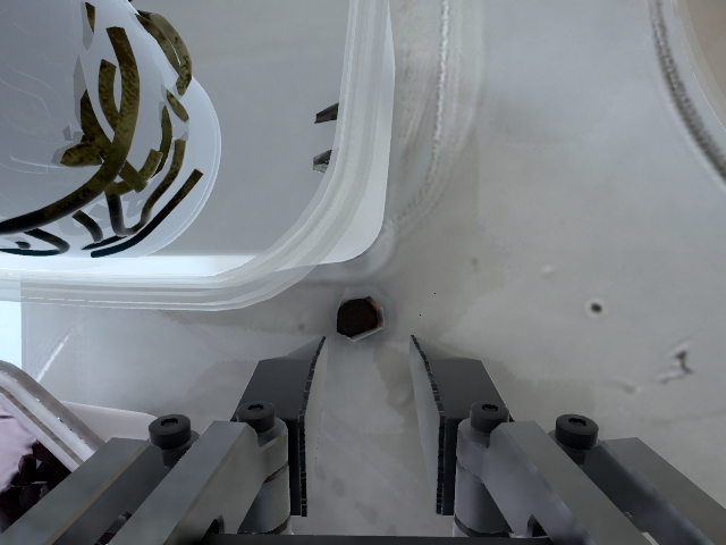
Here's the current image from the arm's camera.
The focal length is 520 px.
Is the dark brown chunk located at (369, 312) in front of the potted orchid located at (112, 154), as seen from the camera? No.
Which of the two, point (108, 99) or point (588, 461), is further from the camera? point (108, 99)
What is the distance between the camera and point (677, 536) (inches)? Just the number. 2.2
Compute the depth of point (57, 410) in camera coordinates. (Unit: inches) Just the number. 5.0
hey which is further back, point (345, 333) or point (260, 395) point (345, 333)
